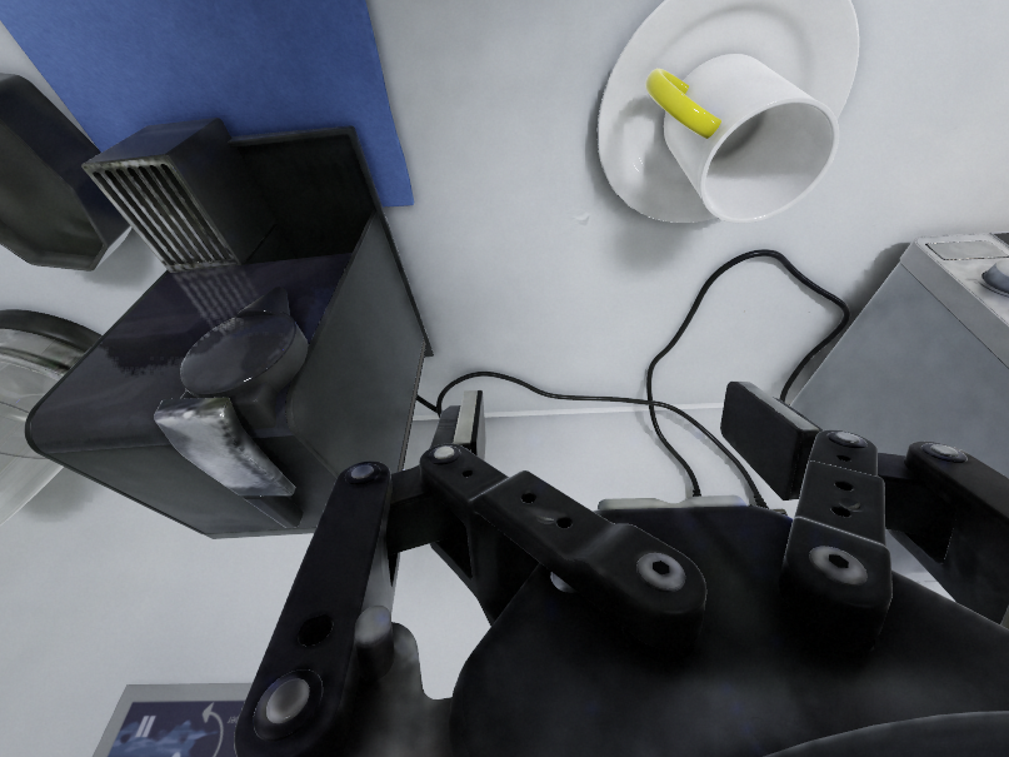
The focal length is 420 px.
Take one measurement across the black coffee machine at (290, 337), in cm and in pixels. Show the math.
Real span ≈ 30.5 cm
Endpoints: (161, 514), (383, 212)
Span in pixels = √((383 - 161)² + (514 - 212)²) = 375 px
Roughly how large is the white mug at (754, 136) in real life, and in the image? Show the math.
Real span ≈ 12.0 cm
Endpoints: (708, 61), (796, 203)
Span in pixels = √((796 - 708)² + (203 - 61)²) = 167 px
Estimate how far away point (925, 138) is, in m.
0.363
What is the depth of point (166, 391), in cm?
25.7
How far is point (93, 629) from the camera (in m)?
0.506
